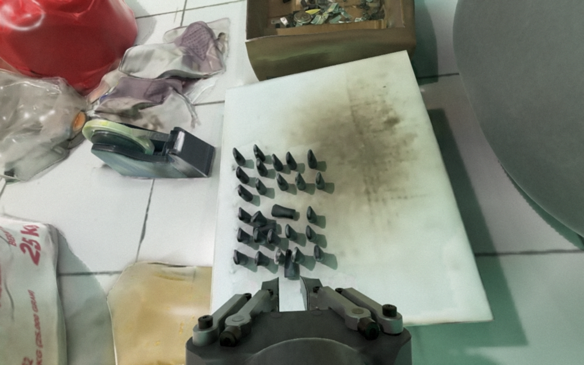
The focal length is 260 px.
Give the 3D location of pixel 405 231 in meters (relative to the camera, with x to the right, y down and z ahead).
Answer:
(0.107, 0.046, 0.249)

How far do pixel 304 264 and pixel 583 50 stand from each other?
290mm

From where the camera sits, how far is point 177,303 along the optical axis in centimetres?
34.3

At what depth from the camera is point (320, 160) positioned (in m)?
0.296

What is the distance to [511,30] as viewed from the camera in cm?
27.1

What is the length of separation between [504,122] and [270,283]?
0.309 metres

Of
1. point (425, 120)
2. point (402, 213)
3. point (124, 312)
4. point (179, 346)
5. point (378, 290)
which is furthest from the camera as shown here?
point (124, 312)

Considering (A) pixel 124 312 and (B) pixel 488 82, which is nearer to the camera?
(B) pixel 488 82

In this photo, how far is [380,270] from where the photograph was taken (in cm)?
23.9

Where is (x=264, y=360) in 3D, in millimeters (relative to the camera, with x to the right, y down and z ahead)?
(-8, 54, 79)

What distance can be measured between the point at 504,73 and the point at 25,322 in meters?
0.590

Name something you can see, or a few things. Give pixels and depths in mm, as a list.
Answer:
- crumpled purple sheet (133,92): 525 mm
- crumpled packaging (205,59): 554 mm
- black tape dispenser (121,151): 403 mm

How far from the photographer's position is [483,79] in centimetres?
31.9

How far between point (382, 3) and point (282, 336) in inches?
25.67

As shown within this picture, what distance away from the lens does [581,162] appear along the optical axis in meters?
0.231

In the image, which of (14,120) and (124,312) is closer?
(124,312)

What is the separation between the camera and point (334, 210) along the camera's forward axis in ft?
0.882

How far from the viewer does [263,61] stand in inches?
16.42
